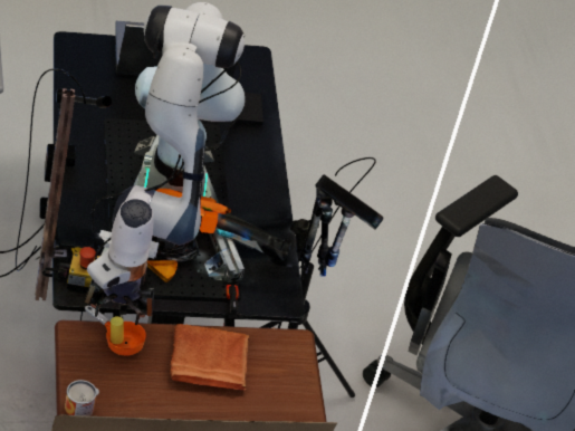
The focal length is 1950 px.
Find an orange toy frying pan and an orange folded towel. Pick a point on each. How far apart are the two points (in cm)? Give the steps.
Orange toy frying pan: at (136, 337), depth ≈ 445.2 cm
Orange folded towel: at (221, 358), depth ≈ 442.8 cm
Difference in the image plane ≈ 19.9 cm
Depth difference = 445.2 - 442.8 = 2.4 cm
Straight-line distance = sqrt(difference in the image plane^2 + depth difference^2) = sqrt(19.9^2 + 2.4^2) = 20.0 cm
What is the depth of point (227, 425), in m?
4.13
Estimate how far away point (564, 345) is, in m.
4.61
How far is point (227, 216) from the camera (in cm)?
474.9
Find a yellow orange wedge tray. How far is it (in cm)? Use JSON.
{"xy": [163, 267], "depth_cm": 467.5}
